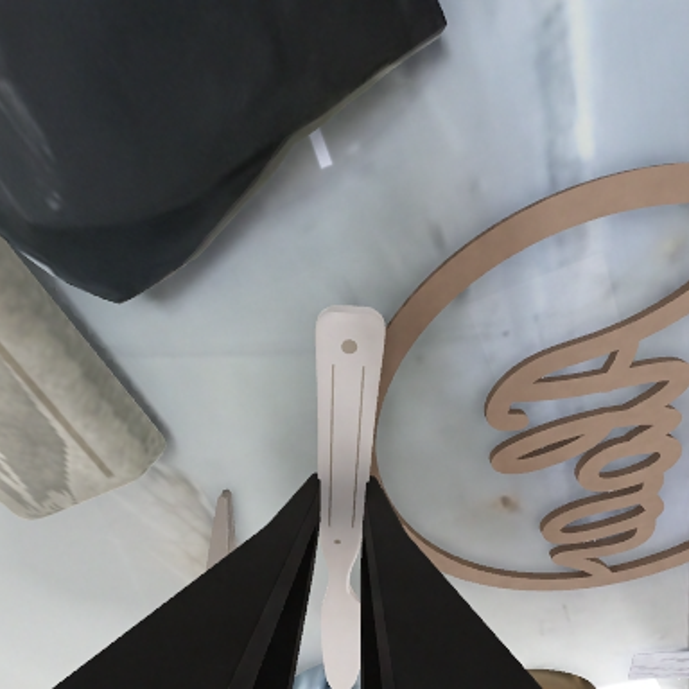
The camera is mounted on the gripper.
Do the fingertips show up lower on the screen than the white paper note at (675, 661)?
No.
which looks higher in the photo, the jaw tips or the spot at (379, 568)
The jaw tips.
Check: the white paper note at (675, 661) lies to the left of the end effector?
no
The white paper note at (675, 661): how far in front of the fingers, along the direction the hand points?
43mm forward.
